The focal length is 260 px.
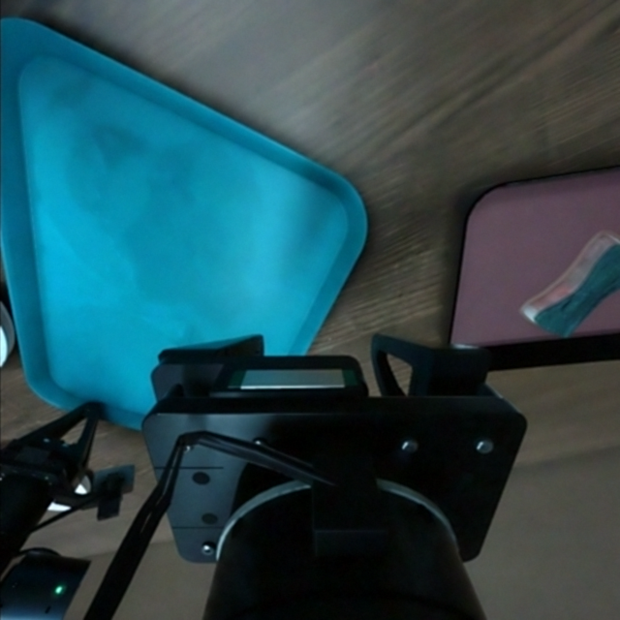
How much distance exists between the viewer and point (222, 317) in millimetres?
298

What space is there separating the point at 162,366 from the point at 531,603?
0.532 meters

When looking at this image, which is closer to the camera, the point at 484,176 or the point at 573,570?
the point at 484,176

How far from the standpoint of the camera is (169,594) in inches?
21.32

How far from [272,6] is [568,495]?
65.1cm

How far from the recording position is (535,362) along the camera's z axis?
0.271 metres

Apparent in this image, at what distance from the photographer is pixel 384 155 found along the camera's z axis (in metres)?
0.215

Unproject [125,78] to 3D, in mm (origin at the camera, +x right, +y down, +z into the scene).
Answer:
(-128, -160, 184)

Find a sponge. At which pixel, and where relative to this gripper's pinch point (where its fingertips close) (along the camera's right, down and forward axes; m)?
(565, 315), offset (0.238, -0.016, 0.079)

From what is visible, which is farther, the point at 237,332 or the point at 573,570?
the point at 573,570

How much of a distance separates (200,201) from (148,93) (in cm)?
7.7

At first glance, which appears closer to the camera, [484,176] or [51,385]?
[484,176]

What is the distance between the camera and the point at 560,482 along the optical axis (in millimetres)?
398

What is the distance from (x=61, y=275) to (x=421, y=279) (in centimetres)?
37.4

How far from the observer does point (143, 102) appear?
19.9cm

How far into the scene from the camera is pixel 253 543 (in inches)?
1.97

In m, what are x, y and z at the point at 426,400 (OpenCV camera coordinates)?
(0.032, 0.025, 0.072)

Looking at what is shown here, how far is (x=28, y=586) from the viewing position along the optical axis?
241mm
